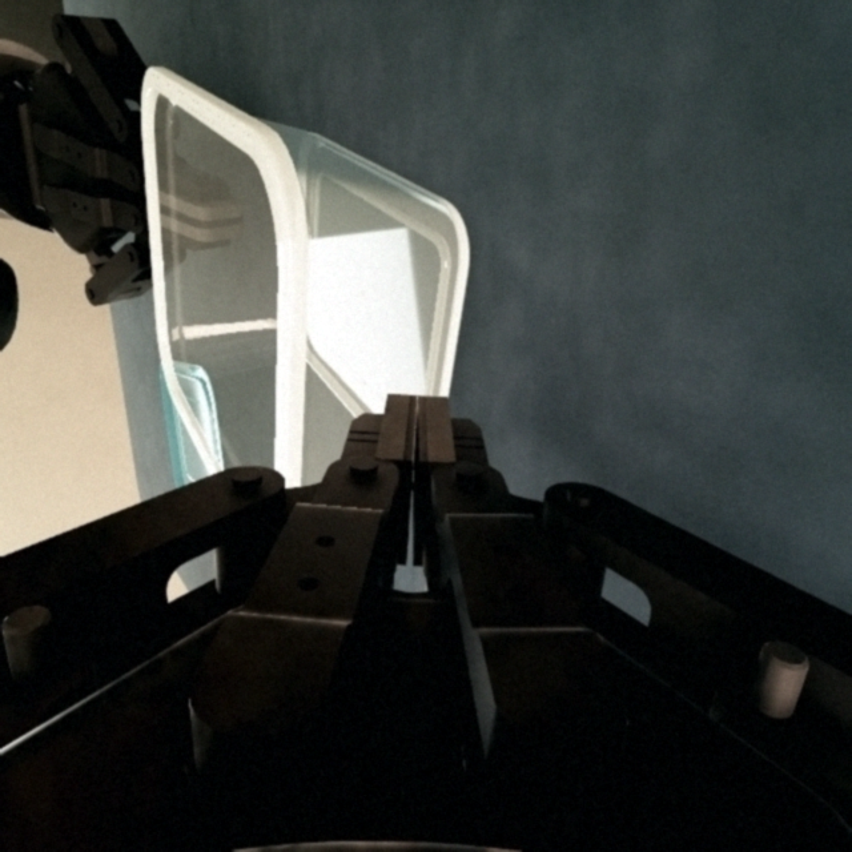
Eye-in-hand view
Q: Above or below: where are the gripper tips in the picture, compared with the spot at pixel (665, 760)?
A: The gripper tips appear above the spot at pixel (665, 760) in the picture.
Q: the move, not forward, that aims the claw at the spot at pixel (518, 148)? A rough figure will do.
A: The move is 2 cm right and 6 cm up.
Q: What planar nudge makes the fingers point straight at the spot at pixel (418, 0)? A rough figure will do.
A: Jog 0 cm right and 10 cm up.
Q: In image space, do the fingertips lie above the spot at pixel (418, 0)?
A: No.
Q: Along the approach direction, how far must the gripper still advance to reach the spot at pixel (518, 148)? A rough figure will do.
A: Approx. 3 cm.
